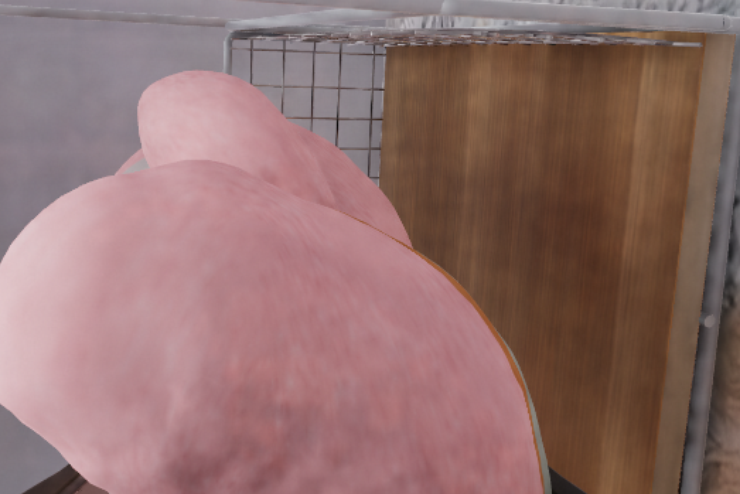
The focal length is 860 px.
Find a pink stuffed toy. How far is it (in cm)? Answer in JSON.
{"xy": [224, 381], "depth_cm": 9.1}
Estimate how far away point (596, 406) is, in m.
0.232
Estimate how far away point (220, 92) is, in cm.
15.4
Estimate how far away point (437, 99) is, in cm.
32.2
